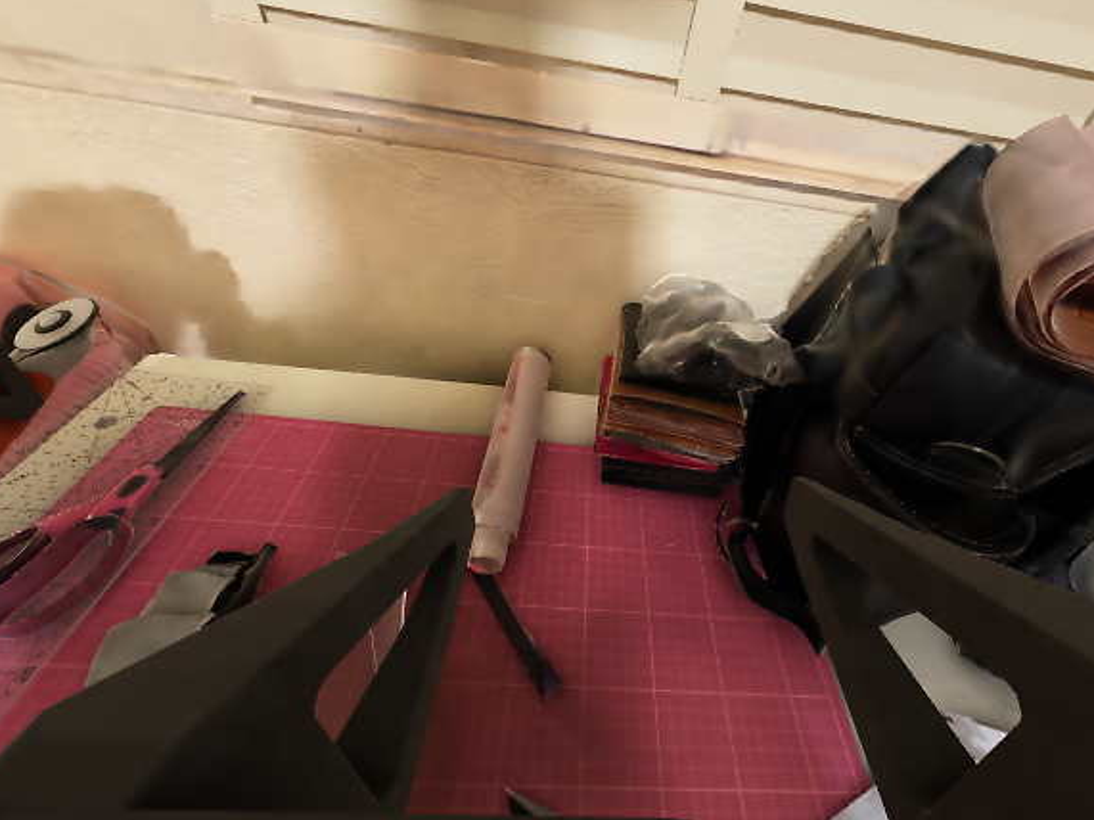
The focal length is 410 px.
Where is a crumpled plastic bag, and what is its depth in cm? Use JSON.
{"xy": [686, 328], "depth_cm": 32.3}
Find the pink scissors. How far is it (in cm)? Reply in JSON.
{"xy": [20, 577], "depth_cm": 25.8}
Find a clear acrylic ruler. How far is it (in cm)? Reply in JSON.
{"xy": [62, 476], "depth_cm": 32.4}
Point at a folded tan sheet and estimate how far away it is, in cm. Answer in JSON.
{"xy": [648, 401], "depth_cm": 32.2}
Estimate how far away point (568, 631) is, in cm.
30.1
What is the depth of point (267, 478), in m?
0.350
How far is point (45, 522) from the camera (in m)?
0.289
